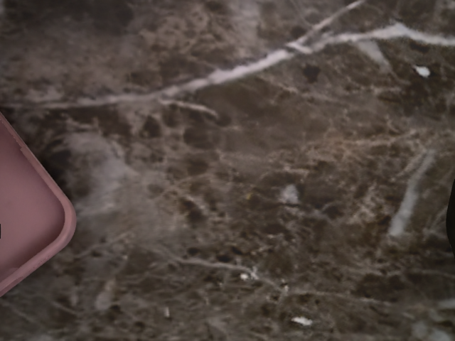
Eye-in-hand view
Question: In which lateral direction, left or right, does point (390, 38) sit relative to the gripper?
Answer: Point (390, 38)? right.

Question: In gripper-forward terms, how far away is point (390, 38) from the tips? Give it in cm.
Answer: Approx. 14.7 centimetres.

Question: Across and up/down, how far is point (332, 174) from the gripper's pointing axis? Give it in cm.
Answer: It's 4.5 centimetres to the right and 4.2 centimetres down.

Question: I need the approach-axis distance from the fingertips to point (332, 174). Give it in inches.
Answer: Around 4.2 inches to go.

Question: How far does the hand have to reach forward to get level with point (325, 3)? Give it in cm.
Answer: Around 15.8 centimetres to go.

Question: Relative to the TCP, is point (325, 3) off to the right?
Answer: Yes

